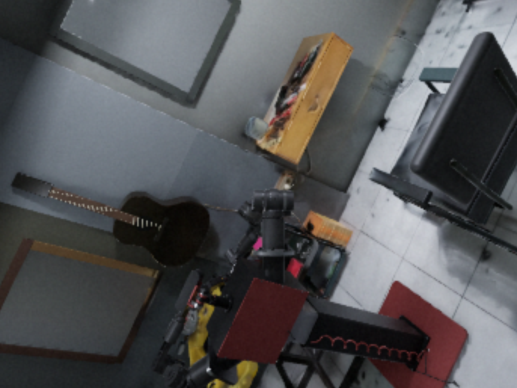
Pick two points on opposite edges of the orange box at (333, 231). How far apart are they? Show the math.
Actual size ~ 34.4 cm
Edge pixels: (306, 220), (349, 238)
Apparent size = sqrt((349 - 306)**2 + (238 - 220)**2) = 47 px
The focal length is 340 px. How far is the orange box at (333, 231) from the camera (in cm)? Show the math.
Depth = focal length * actual size / apparent size = 340 * 34.4 / 47 = 248.9 cm
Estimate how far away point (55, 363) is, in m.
1.987
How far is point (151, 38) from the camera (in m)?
1.875
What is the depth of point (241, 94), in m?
2.200
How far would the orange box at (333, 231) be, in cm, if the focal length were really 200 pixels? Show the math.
Depth = focal length * actual size / apparent size = 200 * 34.4 / 47 = 146.4 cm
